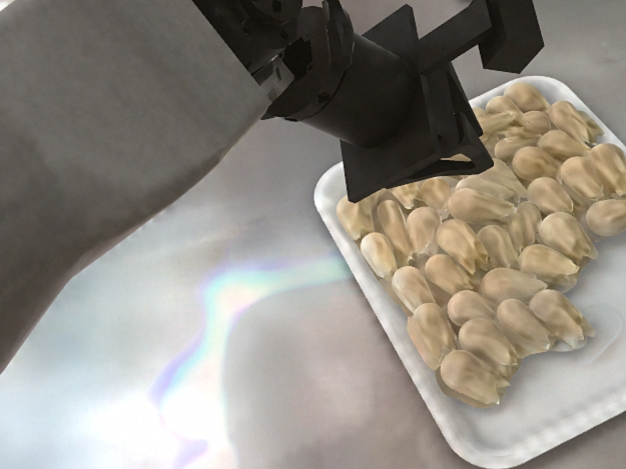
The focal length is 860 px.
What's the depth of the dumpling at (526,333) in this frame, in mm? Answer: 626 mm
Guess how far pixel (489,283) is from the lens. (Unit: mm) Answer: 656 mm
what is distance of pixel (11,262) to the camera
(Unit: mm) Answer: 264 mm
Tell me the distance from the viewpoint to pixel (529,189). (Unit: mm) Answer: 704 mm
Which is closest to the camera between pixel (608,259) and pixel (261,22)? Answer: pixel (261,22)
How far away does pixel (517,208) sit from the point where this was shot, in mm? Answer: 700 mm
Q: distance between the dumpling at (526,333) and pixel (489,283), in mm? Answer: 51 mm
